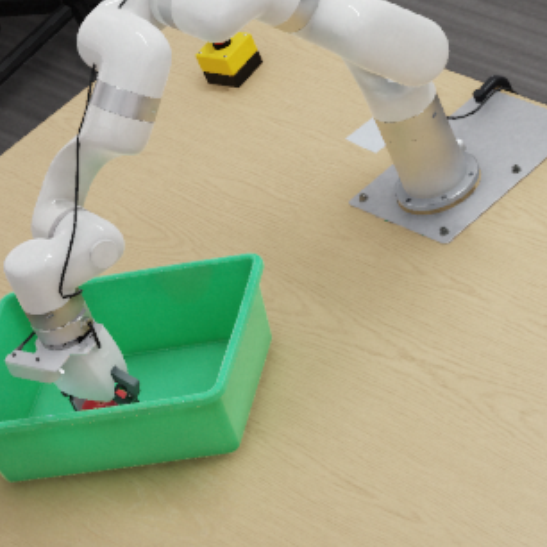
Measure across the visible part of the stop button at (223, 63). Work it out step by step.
Real span ≈ 9.0 cm
Endpoints: (204, 72), (257, 49)
Span in pixels = √((257 - 204)² + (72 - 49)²) = 58 px
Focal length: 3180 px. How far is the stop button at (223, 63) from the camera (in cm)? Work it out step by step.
Depth = focal length · real span / span in pixels = 3180 · 9.0 / 58 = 493.4 cm
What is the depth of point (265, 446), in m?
4.23
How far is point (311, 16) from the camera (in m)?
4.27
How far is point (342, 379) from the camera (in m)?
4.28
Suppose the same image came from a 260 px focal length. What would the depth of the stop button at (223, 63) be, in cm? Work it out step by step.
Depth = focal length · real span / span in pixels = 260 · 9.0 / 58 = 40.3 cm
